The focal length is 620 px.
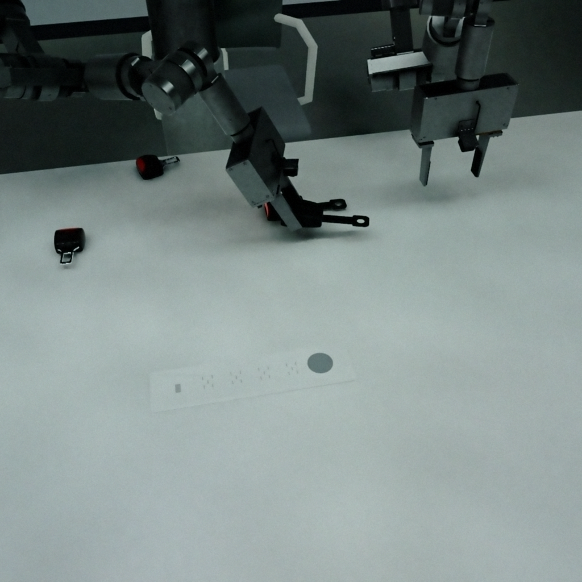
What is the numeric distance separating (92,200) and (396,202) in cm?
59.8

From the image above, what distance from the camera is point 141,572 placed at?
0.725 m

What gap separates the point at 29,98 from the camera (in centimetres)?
105.3

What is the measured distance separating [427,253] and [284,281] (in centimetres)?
26.4

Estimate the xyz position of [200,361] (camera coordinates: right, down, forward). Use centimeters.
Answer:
(-13.8, 10.7, 94.2)

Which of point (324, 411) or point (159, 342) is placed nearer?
point (324, 411)

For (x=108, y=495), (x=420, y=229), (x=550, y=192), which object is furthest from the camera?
(x=550, y=192)

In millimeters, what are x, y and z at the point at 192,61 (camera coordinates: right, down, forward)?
(-142, -331, 894)

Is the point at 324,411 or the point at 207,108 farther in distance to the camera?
the point at 207,108

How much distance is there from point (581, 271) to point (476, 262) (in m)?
0.177

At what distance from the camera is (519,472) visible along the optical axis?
2.660ft

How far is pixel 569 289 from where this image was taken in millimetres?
1044

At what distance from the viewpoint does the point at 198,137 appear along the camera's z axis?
1.435 m

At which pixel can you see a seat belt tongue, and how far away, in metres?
[69, 240], 1.101 metres

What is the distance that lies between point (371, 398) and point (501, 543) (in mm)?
250

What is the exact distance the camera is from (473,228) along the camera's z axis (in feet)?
3.798

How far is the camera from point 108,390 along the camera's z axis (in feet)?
2.972

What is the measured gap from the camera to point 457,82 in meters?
1.008
